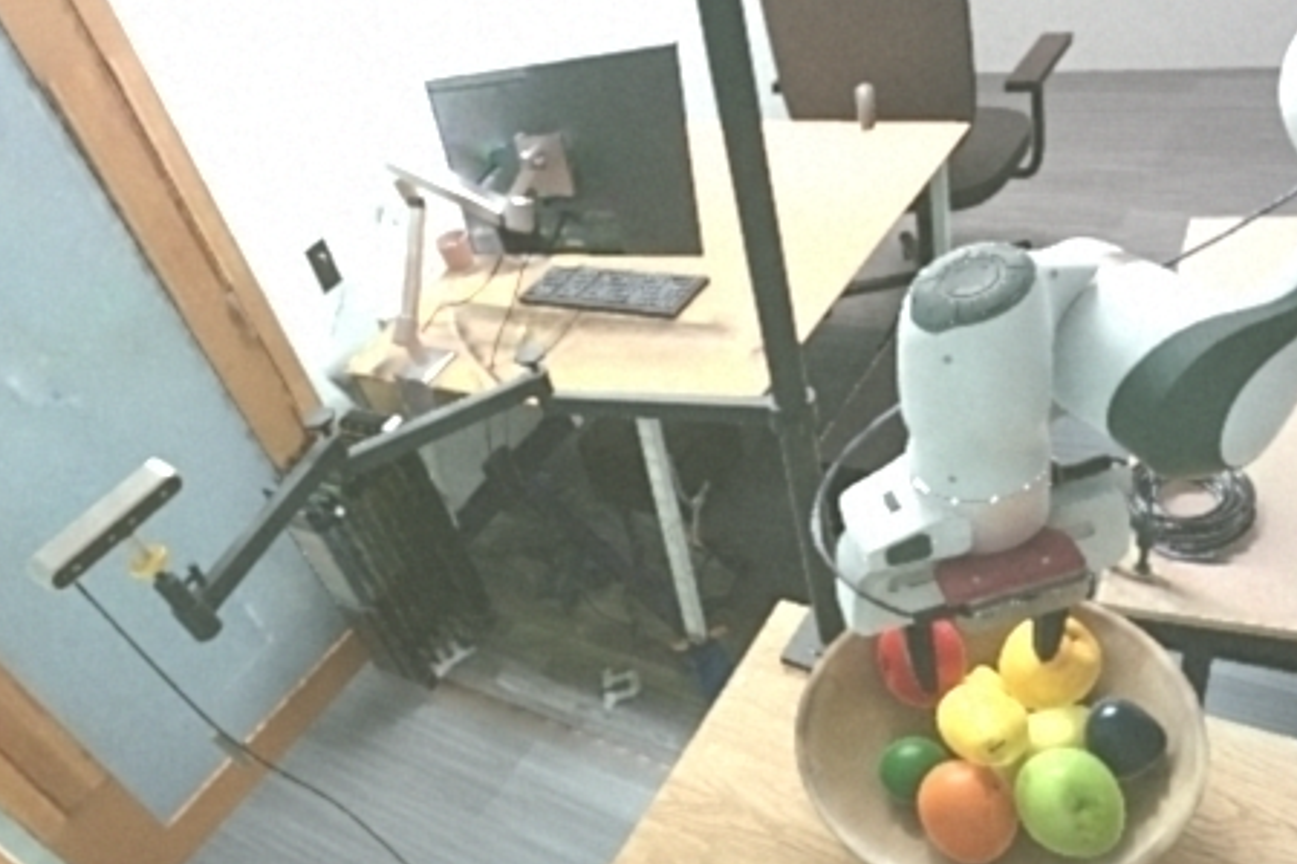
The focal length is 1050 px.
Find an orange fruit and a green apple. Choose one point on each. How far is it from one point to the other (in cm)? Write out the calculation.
Orange fruit: pixel (963, 801), depth: about 82.6 cm
Green apple: pixel (1067, 801), depth: about 79.5 cm
Gap across the image: about 7.0 cm
Depth gap = 82.6 - 79.5 = 3.1 cm
Straight-line distance = sqrt(gap across the image^2 + depth gap^2) = sqrt(7.0^2 + 3.1^2) = 7.7 cm
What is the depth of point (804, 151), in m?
2.364
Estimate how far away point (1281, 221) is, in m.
1.709
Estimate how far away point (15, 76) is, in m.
1.606
